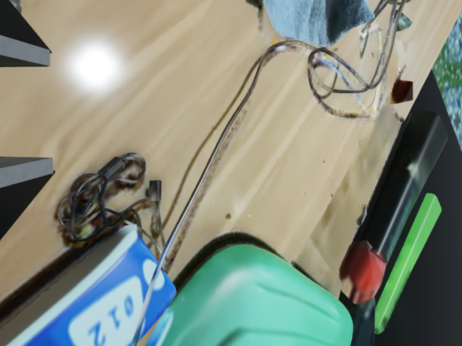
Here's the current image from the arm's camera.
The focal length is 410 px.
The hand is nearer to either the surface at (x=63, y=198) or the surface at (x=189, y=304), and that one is the surface at (x=63, y=198).
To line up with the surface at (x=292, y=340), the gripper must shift right.
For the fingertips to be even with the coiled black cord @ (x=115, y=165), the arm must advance 8 inches.
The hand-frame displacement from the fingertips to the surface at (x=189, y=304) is 1 inch right, 8 inches down and 10 inches forward.
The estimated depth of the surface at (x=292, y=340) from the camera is 19 inches.
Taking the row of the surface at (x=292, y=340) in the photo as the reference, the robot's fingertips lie above it.
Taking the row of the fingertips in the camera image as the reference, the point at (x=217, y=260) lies below it.
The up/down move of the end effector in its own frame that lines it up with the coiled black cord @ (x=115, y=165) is 2 inches down.
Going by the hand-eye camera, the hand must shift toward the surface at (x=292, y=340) down.
